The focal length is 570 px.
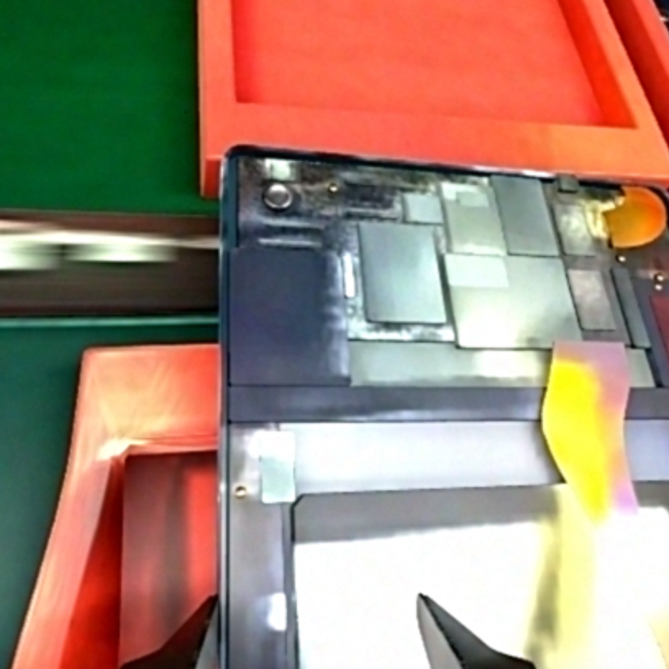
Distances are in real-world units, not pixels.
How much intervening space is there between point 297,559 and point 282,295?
0.067 metres

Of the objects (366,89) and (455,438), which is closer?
(455,438)

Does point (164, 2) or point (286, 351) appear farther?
point (164, 2)

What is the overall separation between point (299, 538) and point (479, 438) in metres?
0.060

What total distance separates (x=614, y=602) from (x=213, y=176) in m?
0.182

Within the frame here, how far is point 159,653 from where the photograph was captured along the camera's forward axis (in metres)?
0.109

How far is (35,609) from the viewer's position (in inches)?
5.81

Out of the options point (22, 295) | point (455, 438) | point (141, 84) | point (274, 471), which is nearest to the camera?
point (274, 471)

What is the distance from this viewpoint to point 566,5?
11.80 inches

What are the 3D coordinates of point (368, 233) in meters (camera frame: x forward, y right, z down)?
(0.175, 0.010, -0.032)

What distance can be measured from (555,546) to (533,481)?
17 mm

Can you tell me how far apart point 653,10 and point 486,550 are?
29.9cm

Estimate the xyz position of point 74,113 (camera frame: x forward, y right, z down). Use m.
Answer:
(0.224, -0.111, -0.094)

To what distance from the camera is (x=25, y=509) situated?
0.570 feet

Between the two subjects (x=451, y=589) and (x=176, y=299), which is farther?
(x=176, y=299)

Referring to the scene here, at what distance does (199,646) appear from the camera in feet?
0.366

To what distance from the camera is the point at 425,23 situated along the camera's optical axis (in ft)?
0.900

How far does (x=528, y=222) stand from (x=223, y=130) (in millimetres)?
115

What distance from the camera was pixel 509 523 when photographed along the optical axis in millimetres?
160

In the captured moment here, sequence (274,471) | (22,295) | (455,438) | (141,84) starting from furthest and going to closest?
(141,84)
(22,295)
(455,438)
(274,471)

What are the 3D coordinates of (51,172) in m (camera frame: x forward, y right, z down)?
(0.213, -0.114, -0.065)

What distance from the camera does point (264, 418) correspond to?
0.150m

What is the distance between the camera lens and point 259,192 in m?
0.170
